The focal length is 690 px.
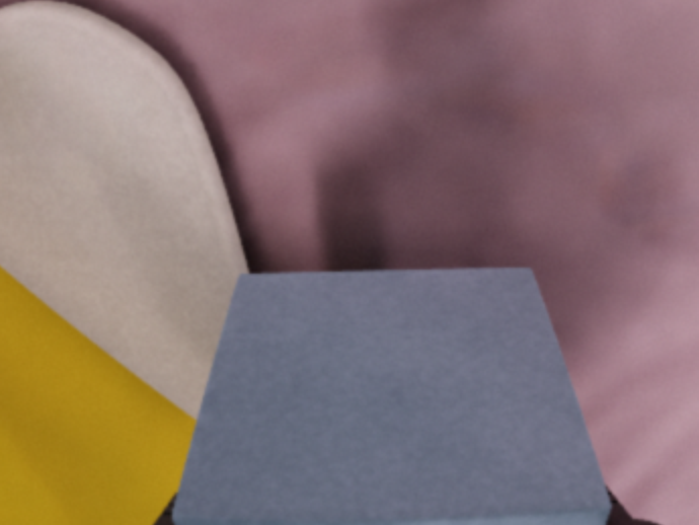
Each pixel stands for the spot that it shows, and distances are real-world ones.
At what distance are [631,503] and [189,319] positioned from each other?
176 mm

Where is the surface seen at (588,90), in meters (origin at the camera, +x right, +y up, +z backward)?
(0.060, 0.044, -0.163)

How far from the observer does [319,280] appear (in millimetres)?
155

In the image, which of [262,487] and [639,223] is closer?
[262,487]

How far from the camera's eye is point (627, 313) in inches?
7.69

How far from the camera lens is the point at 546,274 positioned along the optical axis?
190mm

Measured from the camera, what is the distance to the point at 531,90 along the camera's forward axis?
164 mm

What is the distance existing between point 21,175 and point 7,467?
78 millimetres

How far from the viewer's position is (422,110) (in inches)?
6.64

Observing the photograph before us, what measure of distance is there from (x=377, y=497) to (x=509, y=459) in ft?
0.074

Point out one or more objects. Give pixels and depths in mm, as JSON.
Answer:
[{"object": "flat rounded slab", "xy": [96, 215], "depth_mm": 179}]

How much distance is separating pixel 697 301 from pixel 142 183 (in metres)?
0.165

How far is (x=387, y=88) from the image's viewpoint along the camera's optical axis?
0.546ft

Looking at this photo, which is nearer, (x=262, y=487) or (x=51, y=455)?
(x=262, y=487)

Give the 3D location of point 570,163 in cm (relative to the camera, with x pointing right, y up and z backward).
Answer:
(5.8, 2.6, -17.3)

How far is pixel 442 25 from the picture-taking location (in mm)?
158

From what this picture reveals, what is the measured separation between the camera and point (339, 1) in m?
0.156
